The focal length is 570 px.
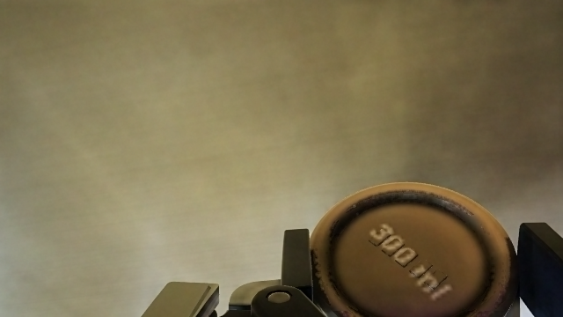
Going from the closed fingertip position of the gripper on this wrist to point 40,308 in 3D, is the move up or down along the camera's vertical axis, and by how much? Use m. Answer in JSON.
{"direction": "down", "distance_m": 0.051}

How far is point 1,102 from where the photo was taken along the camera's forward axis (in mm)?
175

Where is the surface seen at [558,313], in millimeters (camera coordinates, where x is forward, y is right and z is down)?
(136, 66, 37)

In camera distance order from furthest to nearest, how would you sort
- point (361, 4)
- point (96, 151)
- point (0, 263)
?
1. point (0, 263)
2. point (96, 151)
3. point (361, 4)

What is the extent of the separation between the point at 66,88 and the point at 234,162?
0.061 meters

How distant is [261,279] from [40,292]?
11.0 cm

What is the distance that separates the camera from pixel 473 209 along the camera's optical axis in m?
0.163

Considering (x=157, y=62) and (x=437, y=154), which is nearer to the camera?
(x=157, y=62)

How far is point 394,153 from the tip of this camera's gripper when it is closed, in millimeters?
43

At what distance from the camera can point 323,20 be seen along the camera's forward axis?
153 mm

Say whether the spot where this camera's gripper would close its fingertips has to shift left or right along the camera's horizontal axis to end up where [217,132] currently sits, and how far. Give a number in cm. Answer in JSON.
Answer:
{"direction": "left", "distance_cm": 5.9}

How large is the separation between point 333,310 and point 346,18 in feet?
0.255

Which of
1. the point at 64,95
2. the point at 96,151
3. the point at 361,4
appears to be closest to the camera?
the point at 361,4

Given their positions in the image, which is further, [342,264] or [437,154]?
[437,154]

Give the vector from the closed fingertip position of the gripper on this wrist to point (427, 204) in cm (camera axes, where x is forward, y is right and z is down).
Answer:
(0.2, 0.6, -1.3)

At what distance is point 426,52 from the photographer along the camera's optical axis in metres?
0.163

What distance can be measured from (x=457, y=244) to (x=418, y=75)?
51mm

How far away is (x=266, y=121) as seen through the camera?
0.608ft

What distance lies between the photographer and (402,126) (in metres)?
0.189

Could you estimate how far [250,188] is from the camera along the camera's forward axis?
215mm

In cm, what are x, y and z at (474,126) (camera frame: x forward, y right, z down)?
(19.0, 6.4, -1.1)

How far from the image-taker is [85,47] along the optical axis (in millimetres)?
158

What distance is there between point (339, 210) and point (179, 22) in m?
0.071

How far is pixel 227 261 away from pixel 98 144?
93mm

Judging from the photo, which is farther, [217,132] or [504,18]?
[217,132]

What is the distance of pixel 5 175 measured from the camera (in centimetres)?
20.4

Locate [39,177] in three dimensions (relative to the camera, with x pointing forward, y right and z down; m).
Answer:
(0.206, -0.087, 0.007)
